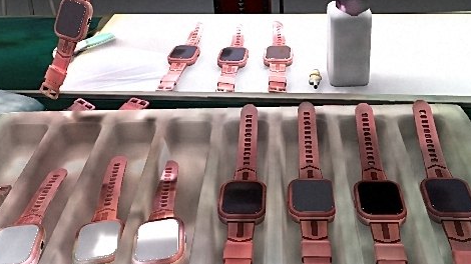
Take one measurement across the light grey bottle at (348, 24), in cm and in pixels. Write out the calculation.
True span ≈ 5.9 cm
Opposite edges: (326, 19), (371, 29)
Apparent span = √((371 − 326)² + (29 − 19)²) = 46 px
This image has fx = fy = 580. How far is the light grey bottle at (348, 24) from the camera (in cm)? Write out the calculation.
Depth = focal length × true span ÷ apparent span = 580 × 5.9 ÷ 46 = 74.4 cm
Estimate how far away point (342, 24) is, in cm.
75.8
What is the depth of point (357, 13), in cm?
75.3
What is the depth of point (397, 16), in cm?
100.5
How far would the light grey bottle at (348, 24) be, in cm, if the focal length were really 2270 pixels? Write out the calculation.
Depth = focal length × true span ÷ apparent span = 2270 × 5.9 ÷ 46 = 291.2 cm
